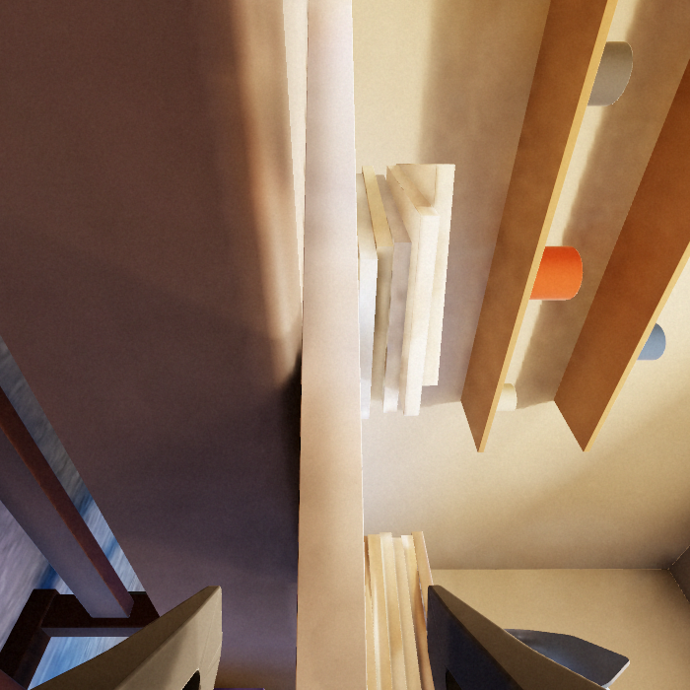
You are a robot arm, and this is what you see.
Q1. How far vertically does the white panel seen at (330, 423) sit from the gripper's forward line, in the gripper's own frame?
A1. 3.0 centimeters up

Q2. What's the distance from my viewpoint to the white panel seen at (330, 423)?
A2. 12.8 centimeters

Q3. How much more must the gripper move forward for its fingers to be level with the surface at (32, 176)?
A3. 1.0 centimeters

Q4. Where does the surface at (32, 176) sit, left or right, with respect to the gripper?
A4. left

Q5. Compute the lateral displacement of the white panel seen at (330, 423) from the center of the fingertips.
A5. 0.1 centimeters right

Q6. For a student exercise: find the displacement, in the gripper frame, from the fingertips to the surface at (304, 327).
A6. 0.7 centimeters left, 5.7 centimeters up, 4.8 centimeters forward

Q7. how far is the surface at (32, 176) off the gripper line vertically in the hand cam
A7. 9.5 centimeters up

